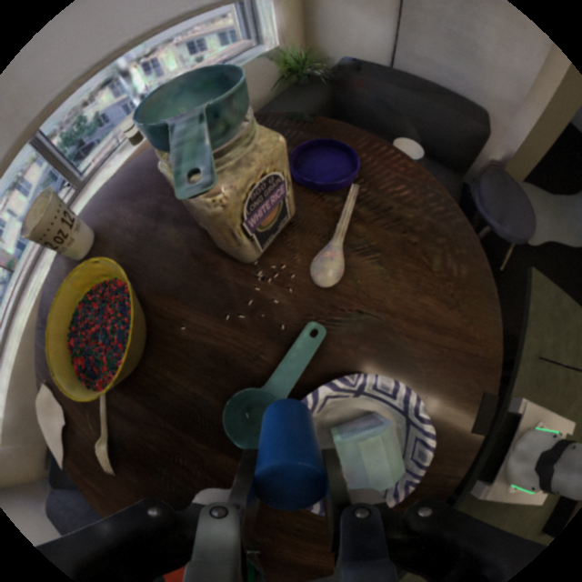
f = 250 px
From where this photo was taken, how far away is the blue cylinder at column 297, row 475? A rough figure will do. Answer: That's 7 centimetres.
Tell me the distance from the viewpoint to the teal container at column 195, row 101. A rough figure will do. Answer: I'd say 17 centimetres.
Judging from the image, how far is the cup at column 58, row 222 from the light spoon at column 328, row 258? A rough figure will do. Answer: Best guess: 39 centimetres.
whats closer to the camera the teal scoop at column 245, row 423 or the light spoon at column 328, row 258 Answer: That would be the teal scoop.
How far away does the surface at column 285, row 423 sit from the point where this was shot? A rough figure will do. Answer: The surface at column 285, row 423 sits about 10 centimetres away.
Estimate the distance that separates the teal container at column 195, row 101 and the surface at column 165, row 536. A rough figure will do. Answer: approx 28 centimetres
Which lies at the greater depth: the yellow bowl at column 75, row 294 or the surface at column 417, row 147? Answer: That's the surface at column 417, row 147.
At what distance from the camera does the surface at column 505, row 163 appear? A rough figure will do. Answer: Roughly 108 centimetres.
